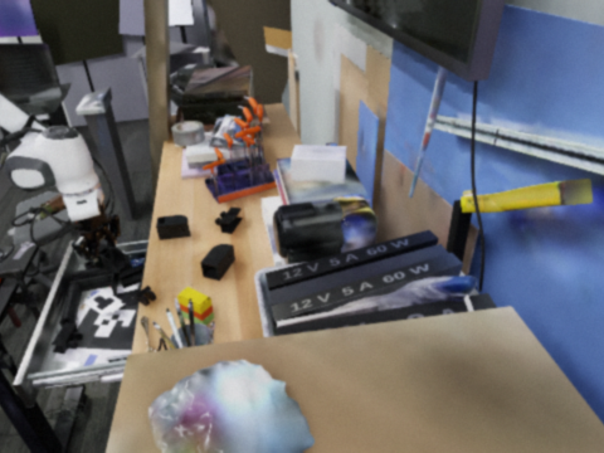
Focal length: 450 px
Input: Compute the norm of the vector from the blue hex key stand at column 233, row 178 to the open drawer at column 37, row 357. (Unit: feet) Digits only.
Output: 2.3
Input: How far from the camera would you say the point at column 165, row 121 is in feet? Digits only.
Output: 5.4
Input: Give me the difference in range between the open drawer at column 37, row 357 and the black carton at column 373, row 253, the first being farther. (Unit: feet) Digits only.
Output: 0.9
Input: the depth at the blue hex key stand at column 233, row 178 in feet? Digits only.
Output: 4.3
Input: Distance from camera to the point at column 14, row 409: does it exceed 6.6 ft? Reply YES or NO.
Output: NO
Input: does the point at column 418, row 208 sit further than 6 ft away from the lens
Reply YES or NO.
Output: NO
